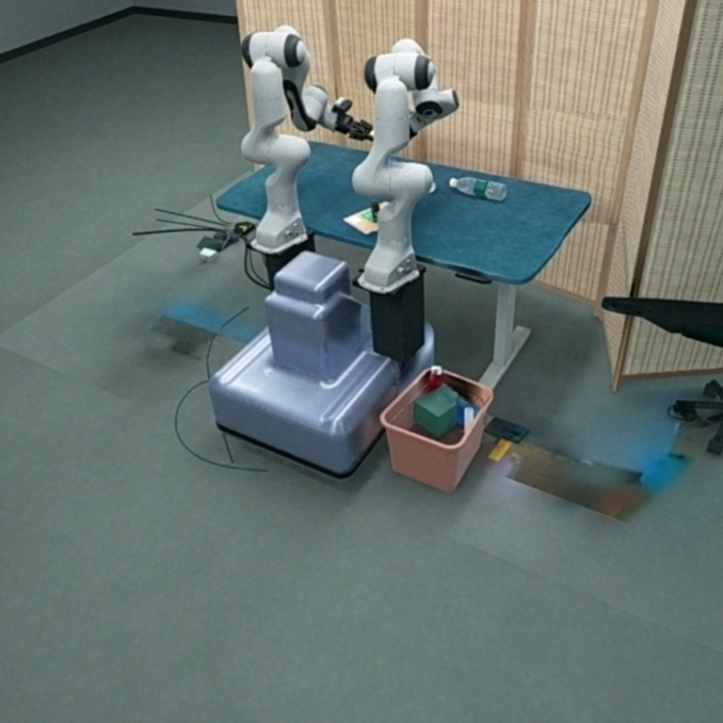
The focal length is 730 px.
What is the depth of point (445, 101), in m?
2.639
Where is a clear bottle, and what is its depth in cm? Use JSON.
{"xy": [499, 195], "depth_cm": 288.7}
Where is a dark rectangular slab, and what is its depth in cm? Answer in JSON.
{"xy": [494, 428], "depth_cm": 290.7}
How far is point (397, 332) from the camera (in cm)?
262.9
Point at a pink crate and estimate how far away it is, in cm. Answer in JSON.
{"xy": [411, 447], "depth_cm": 262.2}
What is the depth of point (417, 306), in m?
2.633
